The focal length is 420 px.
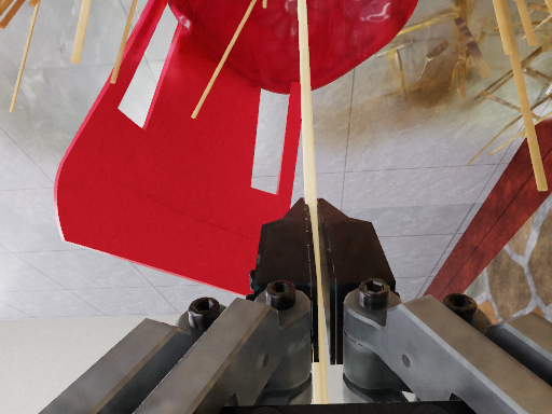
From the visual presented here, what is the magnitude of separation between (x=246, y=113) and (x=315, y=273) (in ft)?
1.898

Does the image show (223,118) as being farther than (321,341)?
Yes

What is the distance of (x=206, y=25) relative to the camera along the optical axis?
588mm

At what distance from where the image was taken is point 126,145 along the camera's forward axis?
18.67 inches

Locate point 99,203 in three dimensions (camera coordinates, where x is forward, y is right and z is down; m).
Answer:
(0.441, -0.186, -0.004)

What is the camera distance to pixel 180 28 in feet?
1.891

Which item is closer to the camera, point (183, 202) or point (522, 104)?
point (522, 104)

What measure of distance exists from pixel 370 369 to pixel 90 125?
1.424 feet

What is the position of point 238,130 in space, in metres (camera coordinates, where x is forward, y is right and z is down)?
(0.621, -0.055, -0.113)

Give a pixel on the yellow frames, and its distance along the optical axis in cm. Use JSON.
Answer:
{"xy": [485, 72], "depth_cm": 49.9}

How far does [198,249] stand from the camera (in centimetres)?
52.2

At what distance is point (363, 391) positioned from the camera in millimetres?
75

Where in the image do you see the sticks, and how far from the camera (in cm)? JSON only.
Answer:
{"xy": [505, 35], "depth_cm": 15.1}

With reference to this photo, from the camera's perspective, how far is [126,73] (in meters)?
0.471

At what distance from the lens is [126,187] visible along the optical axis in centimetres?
46.7

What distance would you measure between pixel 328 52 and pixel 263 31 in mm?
102

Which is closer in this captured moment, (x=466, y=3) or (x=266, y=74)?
(x=266, y=74)

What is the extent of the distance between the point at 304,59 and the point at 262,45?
0.503 meters

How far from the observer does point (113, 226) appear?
17.65 inches
